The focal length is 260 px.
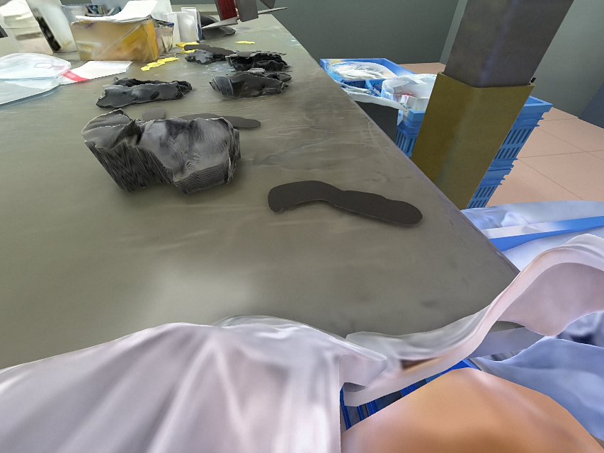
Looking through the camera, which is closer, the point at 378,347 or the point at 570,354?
the point at 378,347

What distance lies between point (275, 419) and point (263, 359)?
20mm

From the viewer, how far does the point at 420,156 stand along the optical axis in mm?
703

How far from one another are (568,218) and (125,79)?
0.914m

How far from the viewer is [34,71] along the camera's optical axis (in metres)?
0.593

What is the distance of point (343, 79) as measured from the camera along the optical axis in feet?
4.206

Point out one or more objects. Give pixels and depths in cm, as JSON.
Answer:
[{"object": "translucent plastic bag", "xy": [2, 83], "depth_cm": 55.8}]

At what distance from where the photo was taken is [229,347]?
0.095 m

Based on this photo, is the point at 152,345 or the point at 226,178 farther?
the point at 226,178

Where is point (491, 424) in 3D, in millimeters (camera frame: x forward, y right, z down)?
(118, 84, 88)

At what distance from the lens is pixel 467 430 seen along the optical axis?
4.55 inches

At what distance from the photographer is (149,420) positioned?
6.7 centimetres

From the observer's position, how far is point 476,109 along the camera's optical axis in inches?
21.32

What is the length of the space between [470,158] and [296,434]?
0.711m

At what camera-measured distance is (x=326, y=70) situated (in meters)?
1.535

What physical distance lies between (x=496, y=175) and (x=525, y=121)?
0.852 ft

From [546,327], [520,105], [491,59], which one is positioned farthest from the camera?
[520,105]

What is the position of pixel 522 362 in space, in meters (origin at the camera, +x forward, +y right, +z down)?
(0.325, 0.269, 0.167)
